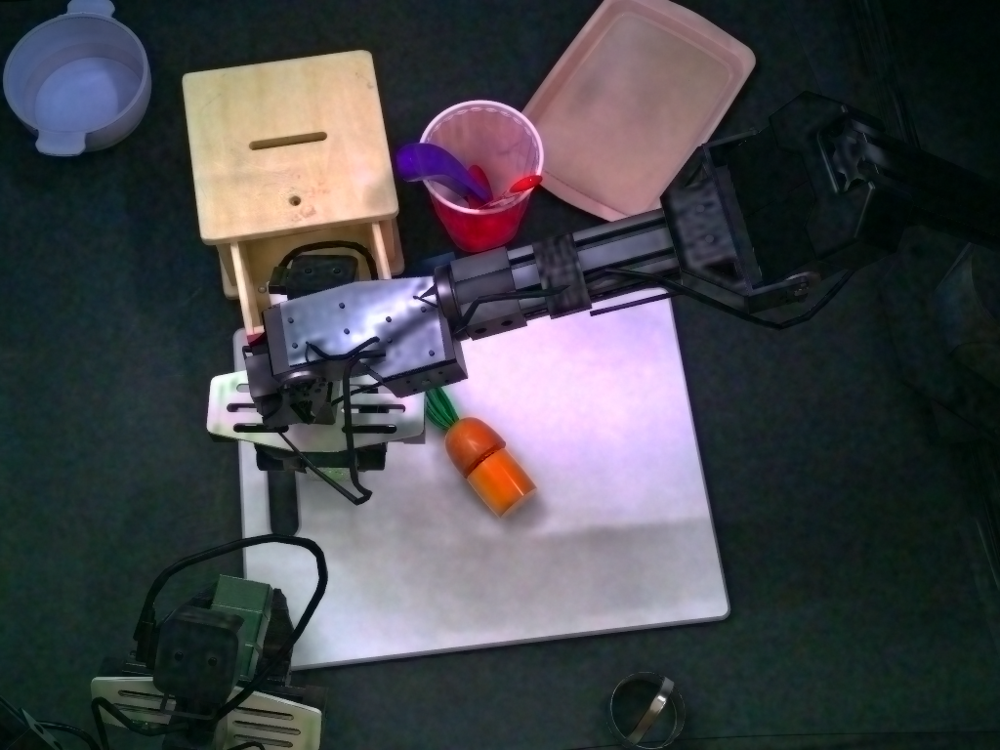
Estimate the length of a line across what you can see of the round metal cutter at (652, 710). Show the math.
Actual span ≈ 5.8 cm
Edge pixels: (605, 710), (685, 710)
Apparent span = 685 − 605 = 80 px
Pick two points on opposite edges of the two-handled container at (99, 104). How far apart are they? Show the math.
Actual span ≈ 12.0 cm
Edge pixels: (23, 124), (139, 39)
Apparent span = √((139 − 23)² + (124 − 39)²) = 144 px
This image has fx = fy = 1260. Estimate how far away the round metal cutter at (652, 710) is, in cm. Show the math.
Depth = focal length × actual span / apparent span = 1260 × 5.8 / 80 = 91.3 cm
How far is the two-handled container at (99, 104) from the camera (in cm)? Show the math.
Depth = focal length × actual span / apparent span = 1260 × 12.0 / 144 = 105.0 cm
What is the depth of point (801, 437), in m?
1.02
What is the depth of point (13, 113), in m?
1.09
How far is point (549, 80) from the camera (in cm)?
111.2
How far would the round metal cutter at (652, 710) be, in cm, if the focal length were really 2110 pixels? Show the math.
Depth = focal length × actual span / apparent span = 2110 × 5.8 / 80 = 153.0 cm
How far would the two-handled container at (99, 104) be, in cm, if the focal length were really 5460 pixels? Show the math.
Depth = focal length × actual span / apparent span = 5460 × 12.0 / 144 = 455.0 cm
